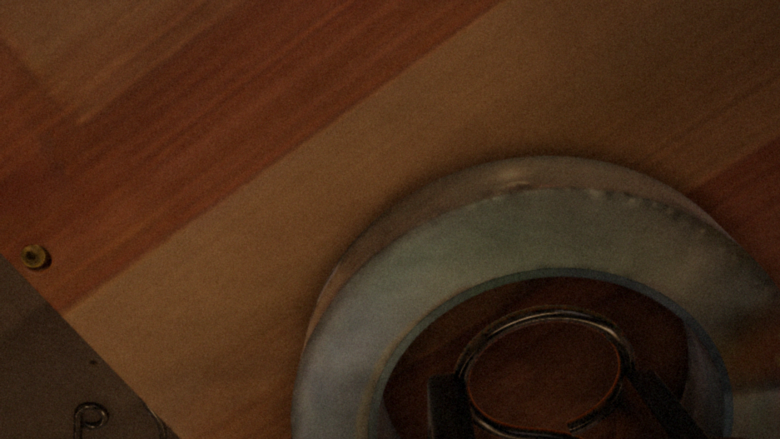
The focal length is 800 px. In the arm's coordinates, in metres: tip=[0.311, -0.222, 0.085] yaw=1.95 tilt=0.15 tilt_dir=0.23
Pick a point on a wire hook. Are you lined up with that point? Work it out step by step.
Wire hook: at (77, 423)
Going straight down, the gripper lands at: (523, 341)
Gap right in the picture ≈ -0.163 m
Gap up in the picture ≈ -0.091 m
Picture right, in the arm's axes = (cos(yaw), sin(yaw)) = (cos(1.95), sin(1.95)) = (-0.370, 0.929)
Picture up, in the arm's axes = (-sin(yaw), cos(yaw)) = (-0.929, -0.370)
Move = gap right × picture right + gap up × picture up = -0.163 × (-0.370, 0.929) + (-0.091) × (-0.929, -0.370) = (0.145, -0.118) m
Goal = tip + move = (0.311, -0.222) + (0.145, -0.118) = (0.456, -0.340) m
Distance to move = √(0.145² + (-0.118)²) = 0.187 m
Lined up (within 0.02 m)? 0.187 ≥ 0.02, so no
